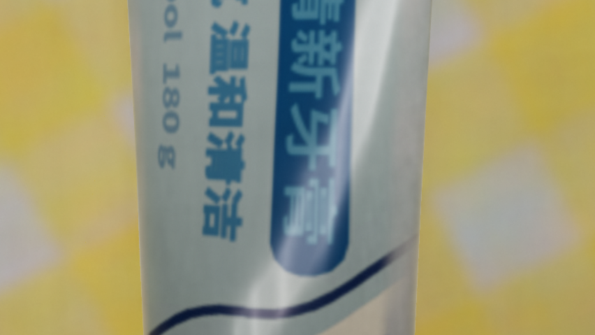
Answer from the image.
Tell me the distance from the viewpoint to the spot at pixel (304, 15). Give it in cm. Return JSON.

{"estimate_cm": 13.1}

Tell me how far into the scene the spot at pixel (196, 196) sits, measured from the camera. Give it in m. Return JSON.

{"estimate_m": 0.134}

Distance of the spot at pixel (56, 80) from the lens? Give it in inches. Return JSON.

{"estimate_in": 9.0}

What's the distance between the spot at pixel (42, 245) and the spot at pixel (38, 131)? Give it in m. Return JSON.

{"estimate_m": 0.027}

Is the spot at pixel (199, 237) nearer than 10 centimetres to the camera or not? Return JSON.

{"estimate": false}

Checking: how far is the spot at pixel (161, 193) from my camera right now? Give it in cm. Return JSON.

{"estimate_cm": 13.8}

